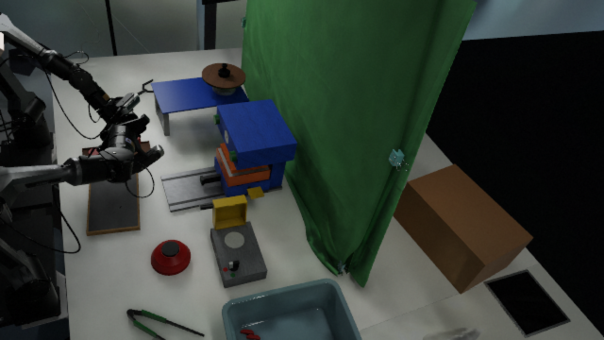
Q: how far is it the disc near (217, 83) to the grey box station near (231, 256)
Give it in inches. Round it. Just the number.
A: 25
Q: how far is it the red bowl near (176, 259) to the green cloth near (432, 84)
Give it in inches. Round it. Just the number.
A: 31
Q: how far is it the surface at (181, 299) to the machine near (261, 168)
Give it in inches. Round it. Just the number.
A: 18
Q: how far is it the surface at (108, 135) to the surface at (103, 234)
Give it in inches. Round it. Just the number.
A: 13
